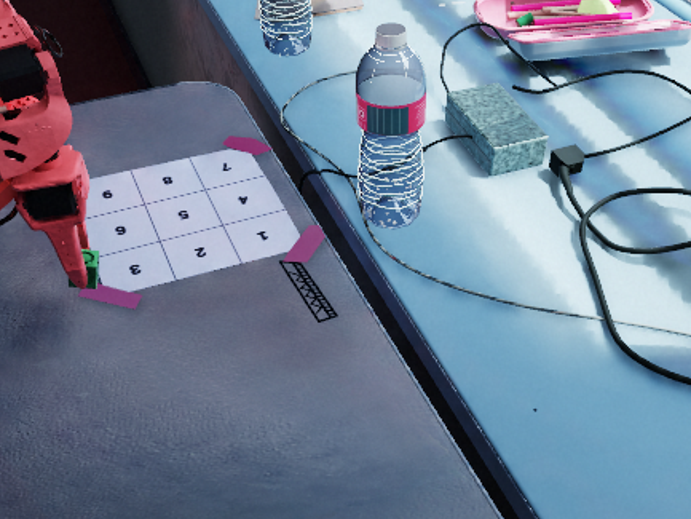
Are the camera and the white paper at (x=177, y=211) separated by more than 500 millimetres?

Yep

What distance is the pink pencil case at (x=535, y=48) from the camera at? (in millimeters)

1071 millimetres

In this picture, how far from the camera is the speckled power adapter at (x=524, y=139)? (in millimeters)

930 millimetres

distance from the pink pencil case at (x=535, y=48) to the white paper at (x=177, y=211)? (in millimeters)

499 millimetres

